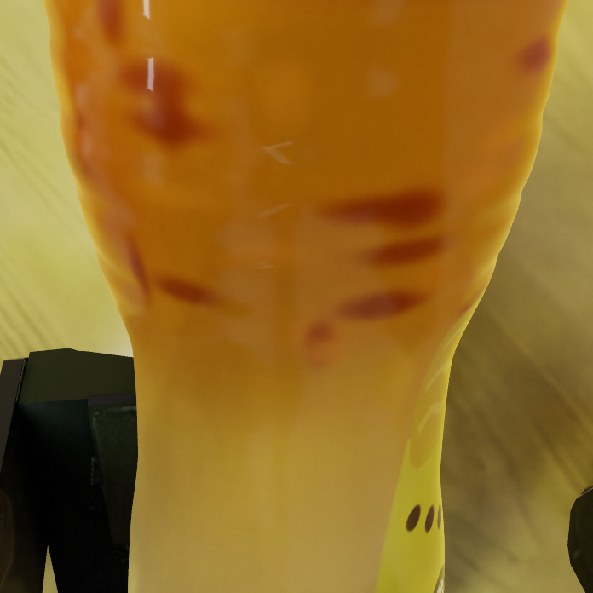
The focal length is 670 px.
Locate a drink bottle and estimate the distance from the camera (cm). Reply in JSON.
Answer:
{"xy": [371, 115], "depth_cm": 6.4}

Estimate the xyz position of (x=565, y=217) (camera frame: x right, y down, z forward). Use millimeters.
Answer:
(110, -33, 278)

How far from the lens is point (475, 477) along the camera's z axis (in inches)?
11.03

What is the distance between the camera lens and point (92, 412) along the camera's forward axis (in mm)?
157

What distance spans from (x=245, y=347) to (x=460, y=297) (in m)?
0.028

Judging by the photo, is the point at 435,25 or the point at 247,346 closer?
the point at 435,25

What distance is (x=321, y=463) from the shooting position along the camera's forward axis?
0.095 meters

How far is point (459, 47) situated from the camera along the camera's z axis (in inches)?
2.49

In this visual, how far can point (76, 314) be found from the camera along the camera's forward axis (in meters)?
0.301

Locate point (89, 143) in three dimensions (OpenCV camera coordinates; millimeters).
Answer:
(-24, -18, 75)

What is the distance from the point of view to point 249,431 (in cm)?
9.3

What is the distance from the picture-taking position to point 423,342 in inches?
3.42

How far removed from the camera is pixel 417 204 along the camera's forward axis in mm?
70

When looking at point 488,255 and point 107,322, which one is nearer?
point 488,255

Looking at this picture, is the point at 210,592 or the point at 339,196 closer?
the point at 339,196

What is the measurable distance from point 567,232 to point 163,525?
0.725 feet

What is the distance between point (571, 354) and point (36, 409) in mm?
209

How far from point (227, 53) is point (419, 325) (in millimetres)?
41
